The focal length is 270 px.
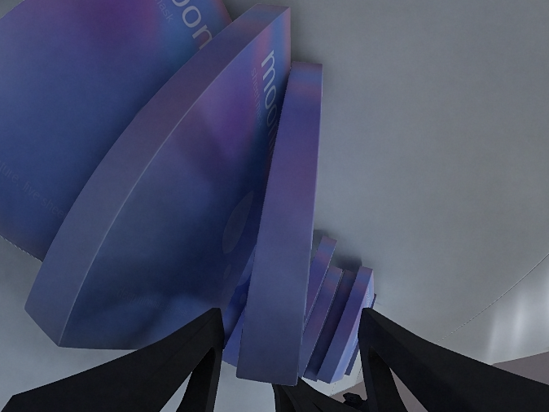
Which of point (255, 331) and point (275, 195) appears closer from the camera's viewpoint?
point (255, 331)

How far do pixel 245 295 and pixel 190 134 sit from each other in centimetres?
18.8

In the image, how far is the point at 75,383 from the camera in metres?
0.033

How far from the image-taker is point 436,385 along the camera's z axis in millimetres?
38

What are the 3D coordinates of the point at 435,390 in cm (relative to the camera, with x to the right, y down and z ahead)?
(3.0, 3.5, 3.8)

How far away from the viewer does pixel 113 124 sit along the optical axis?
0.094 meters

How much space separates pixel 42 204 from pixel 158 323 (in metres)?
0.063

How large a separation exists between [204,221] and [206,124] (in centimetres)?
4.1

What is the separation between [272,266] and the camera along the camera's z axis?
0.089m

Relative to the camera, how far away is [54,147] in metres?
0.074

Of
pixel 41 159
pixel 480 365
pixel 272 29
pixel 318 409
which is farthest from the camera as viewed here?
pixel 318 409

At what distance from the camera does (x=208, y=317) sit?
0.262 ft

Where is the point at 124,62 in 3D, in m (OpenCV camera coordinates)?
(-0.062, -0.059, 0.090)

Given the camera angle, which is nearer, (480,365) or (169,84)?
(480,365)

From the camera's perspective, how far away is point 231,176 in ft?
0.401

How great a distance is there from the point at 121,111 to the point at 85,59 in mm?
28

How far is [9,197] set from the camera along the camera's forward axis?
0.201 ft

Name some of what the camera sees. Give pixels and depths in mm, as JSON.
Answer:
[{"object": "flat blue purple box", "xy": [360, 287], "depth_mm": 326}]
